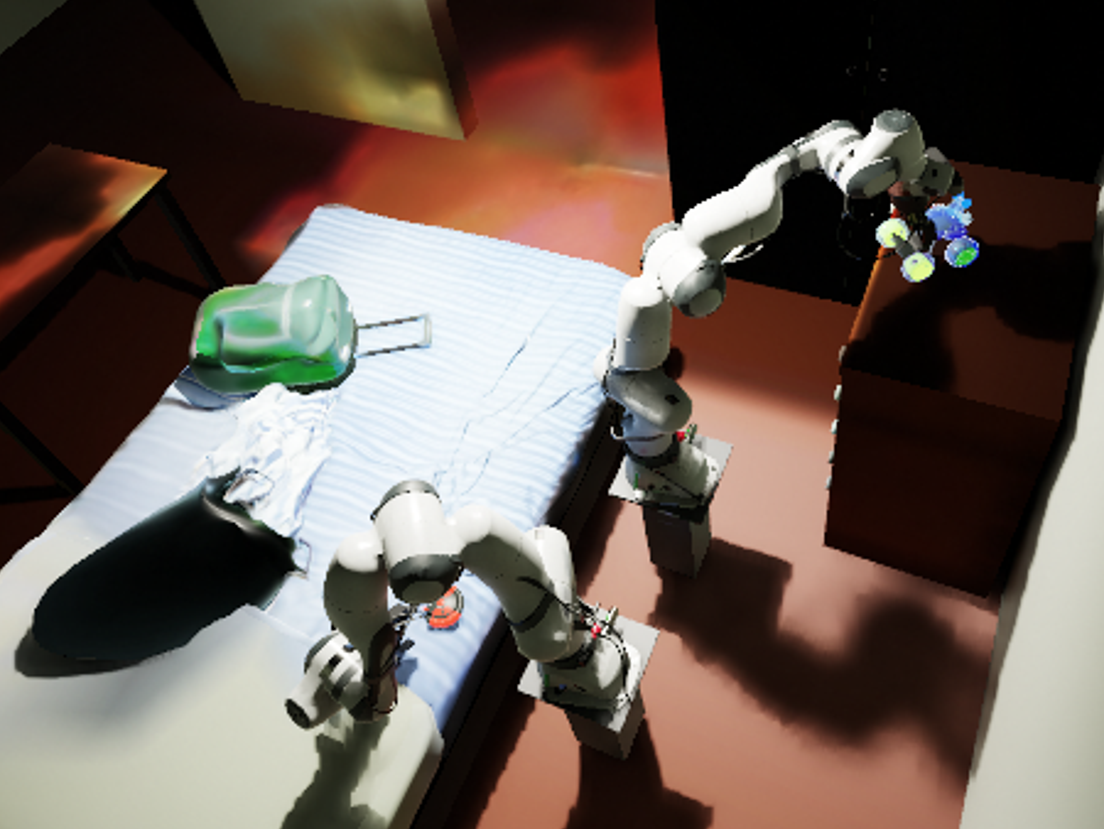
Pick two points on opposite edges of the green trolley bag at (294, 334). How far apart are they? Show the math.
Physical size ≈ 64.6 cm
Edge pixels: (191, 334), (431, 334)
Apparent size = 431 - 191 = 240 px
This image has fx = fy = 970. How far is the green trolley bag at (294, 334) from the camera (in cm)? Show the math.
Distance from the camera = focal length × physical size / apparent size = 970 × 64.6 / 240 = 261.1 cm
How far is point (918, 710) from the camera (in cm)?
234.4
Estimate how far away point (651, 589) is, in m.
2.638
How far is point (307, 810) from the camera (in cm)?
193.9
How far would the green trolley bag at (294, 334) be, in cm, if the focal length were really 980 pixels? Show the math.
Distance from the camera = focal length × physical size / apparent size = 980 × 64.6 / 240 = 263.8 cm
